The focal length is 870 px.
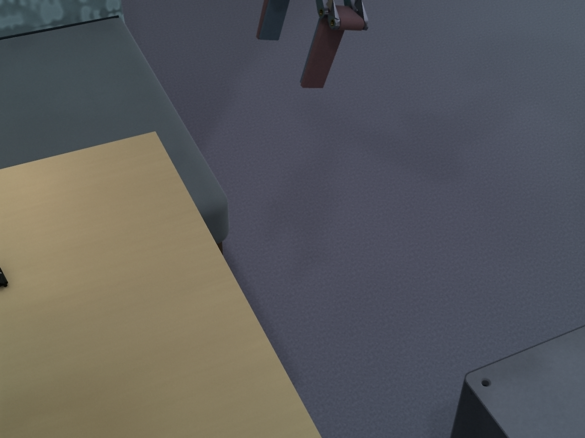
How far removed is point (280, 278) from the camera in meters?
1.65

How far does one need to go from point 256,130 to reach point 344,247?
1.392 ft

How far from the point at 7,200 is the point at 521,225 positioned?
1.27 metres

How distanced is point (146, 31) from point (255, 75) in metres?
0.36

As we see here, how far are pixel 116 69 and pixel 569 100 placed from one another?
1.20 metres

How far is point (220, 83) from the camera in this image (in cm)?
212.7

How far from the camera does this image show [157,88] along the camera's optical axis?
132.5cm

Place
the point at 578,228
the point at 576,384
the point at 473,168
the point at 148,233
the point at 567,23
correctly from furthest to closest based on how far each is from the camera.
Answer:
the point at 567,23
the point at 473,168
the point at 578,228
the point at 576,384
the point at 148,233

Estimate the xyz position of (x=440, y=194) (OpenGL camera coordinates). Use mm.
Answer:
(314, 52, -1832)

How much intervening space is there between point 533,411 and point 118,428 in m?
0.58

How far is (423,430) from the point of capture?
1.40 meters

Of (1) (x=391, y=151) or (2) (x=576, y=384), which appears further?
(1) (x=391, y=151)

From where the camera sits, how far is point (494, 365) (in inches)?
40.12

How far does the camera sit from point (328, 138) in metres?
1.97

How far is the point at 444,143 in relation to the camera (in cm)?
196.2

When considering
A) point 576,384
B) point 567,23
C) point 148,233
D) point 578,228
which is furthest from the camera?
point 567,23

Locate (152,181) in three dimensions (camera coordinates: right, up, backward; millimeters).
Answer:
(-116, 31, -716)

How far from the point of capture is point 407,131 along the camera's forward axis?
199.3cm

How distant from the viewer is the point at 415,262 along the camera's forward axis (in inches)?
66.32

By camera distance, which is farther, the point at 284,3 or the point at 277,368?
the point at 284,3

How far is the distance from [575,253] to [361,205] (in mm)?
436

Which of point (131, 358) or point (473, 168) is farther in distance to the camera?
point (473, 168)

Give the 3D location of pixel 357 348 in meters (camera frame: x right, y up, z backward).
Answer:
(0.115, -0.228, -1.527)
